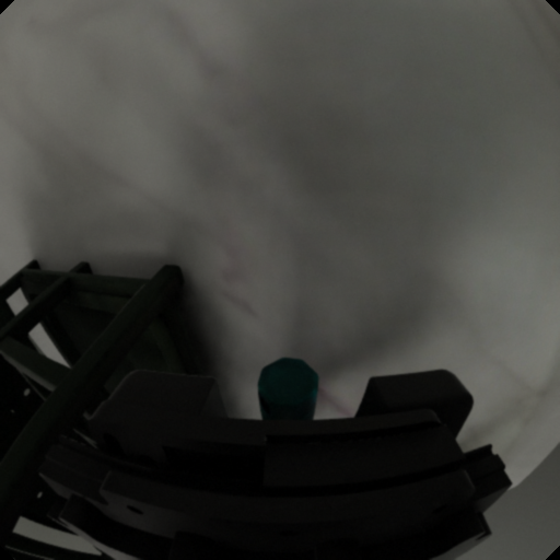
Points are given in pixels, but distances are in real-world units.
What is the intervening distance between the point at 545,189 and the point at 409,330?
10.2cm

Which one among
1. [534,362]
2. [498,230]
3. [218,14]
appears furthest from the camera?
[534,362]

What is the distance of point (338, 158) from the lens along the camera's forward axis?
0.093 meters

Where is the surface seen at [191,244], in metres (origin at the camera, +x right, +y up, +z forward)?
(-0.044, 0.018, 0.127)

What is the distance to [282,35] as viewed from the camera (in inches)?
2.74

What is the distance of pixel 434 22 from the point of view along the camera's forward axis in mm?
53

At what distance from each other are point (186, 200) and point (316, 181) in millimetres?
60

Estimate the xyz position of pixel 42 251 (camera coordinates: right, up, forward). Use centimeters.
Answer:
(-20.3, 2.5, 16.2)

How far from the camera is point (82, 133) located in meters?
0.103

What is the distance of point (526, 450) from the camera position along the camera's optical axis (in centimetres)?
19.0

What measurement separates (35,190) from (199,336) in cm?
16.9

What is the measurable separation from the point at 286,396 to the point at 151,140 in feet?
0.404

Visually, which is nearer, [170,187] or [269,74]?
[269,74]

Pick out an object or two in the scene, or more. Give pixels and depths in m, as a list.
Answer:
- teal handled utensil (281, 391): 0.090 m

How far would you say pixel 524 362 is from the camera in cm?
12.2

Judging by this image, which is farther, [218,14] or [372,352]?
[372,352]

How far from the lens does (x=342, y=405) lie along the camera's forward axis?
17.3 cm

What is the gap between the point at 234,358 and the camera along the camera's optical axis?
0.167m
